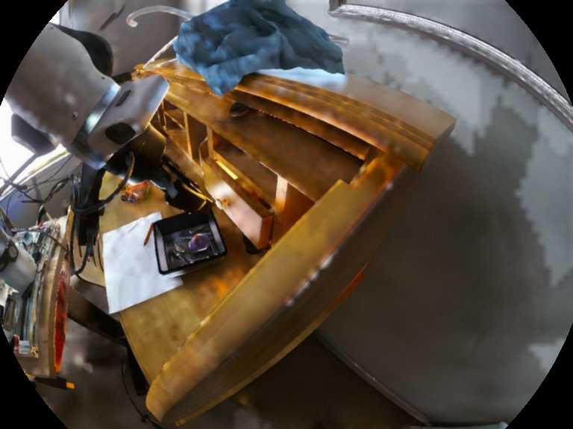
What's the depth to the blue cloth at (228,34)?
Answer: 17 centimeters
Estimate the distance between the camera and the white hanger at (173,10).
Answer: 12 centimeters
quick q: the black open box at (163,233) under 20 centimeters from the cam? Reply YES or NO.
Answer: NO
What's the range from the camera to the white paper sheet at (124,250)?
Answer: 47 centimeters
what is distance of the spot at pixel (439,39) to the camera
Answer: 18 centimeters
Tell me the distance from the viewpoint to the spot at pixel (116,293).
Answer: 38 centimeters
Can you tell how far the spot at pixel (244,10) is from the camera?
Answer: 16 centimeters
